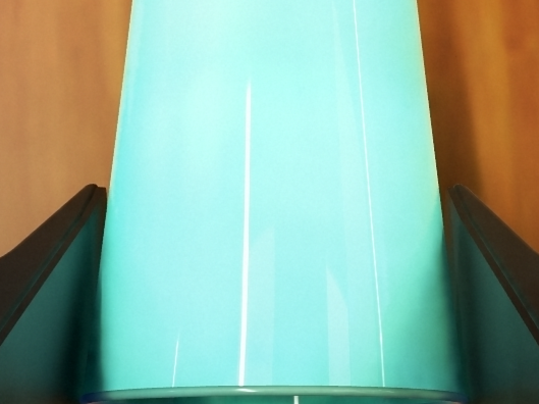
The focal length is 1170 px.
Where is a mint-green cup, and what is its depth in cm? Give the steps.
Pixel: (229, 94)
Endpoints: (115, 140), (433, 140)
Span in the image = 433 - 115 = 318 px
Physical span ≈ 4.0 cm
Distance = focal length · physical span / span in the image = 1170 · 4.0 / 318 = 14.7 cm
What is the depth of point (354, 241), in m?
0.135
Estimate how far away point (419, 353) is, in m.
0.135
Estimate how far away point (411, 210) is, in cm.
14.2
